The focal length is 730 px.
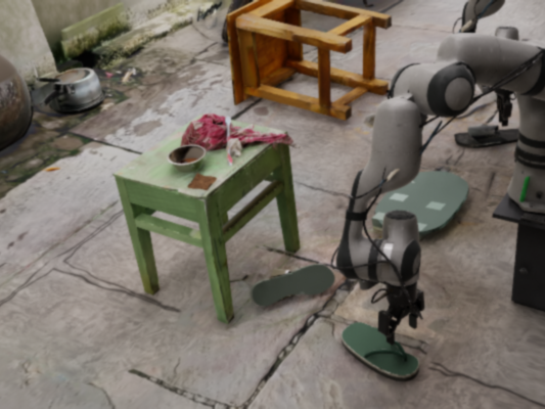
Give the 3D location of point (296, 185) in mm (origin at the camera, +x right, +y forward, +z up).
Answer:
(87, 2712, 70)

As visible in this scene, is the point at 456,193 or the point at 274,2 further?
the point at 274,2

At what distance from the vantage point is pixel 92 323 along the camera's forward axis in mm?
2179

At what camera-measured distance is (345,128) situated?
3.05m

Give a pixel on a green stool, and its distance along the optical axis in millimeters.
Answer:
(142, 198), 2034 millimeters

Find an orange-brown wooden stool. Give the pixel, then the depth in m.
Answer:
(273,48), 3.428 m

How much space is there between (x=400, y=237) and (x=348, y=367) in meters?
0.45

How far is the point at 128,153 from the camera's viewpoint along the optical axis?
3.07 m

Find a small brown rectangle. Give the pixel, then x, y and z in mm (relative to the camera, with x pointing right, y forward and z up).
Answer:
(206, 183), at (-176, 1940, 56)

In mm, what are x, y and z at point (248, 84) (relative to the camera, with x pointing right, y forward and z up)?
(-107, 3324, 545)

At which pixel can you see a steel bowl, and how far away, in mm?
[187, 157], 2065 mm

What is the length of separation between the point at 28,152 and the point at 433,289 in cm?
191.1

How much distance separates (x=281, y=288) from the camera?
2.15m

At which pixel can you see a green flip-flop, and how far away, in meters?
[365, 347], 1.946 meters

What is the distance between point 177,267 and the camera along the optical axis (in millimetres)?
2368

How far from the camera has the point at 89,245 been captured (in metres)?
2.53

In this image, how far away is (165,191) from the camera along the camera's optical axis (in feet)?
6.43

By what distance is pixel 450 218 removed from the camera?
2.36m

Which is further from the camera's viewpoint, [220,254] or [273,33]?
[273,33]

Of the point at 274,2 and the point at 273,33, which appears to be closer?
the point at 273,33

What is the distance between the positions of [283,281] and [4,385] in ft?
2.71

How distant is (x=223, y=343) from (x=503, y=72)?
1.03m
